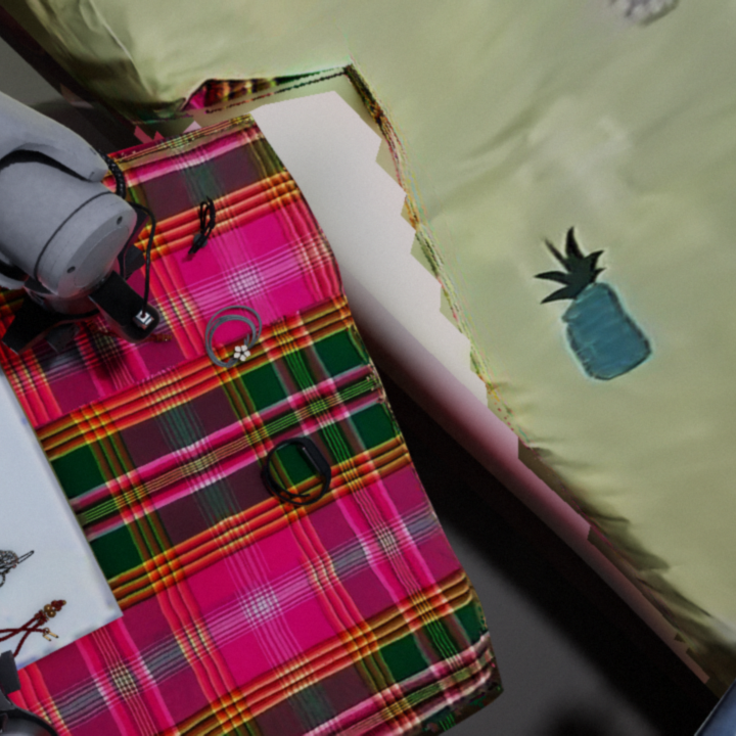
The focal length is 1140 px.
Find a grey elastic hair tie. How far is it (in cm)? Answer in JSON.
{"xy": [242, 355], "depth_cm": 106.6}
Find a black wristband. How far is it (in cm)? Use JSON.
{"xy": [307, 452], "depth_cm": 107.6}
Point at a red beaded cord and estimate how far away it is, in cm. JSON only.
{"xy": [53, 604], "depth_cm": 96.7}
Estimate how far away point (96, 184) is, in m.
0.747
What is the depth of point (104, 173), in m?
0.747
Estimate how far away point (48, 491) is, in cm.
97.6
